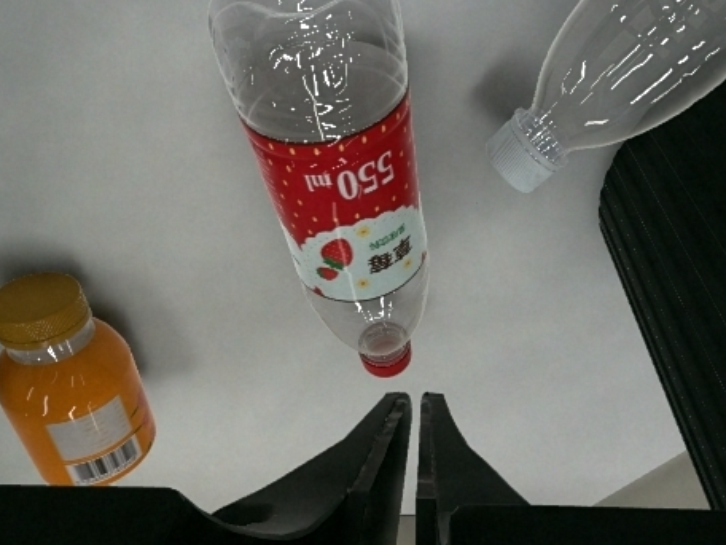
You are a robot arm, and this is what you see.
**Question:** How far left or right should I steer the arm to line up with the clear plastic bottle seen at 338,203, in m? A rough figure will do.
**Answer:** left: 0.03

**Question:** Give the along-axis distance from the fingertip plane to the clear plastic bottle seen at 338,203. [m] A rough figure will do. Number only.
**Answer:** 0.09

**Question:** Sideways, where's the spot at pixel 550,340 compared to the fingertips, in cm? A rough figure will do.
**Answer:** right: 9

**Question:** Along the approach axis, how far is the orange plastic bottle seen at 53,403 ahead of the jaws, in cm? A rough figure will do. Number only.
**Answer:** 8

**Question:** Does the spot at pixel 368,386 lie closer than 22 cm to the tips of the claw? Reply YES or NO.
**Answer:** NO.

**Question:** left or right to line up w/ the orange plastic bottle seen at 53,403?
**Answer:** left

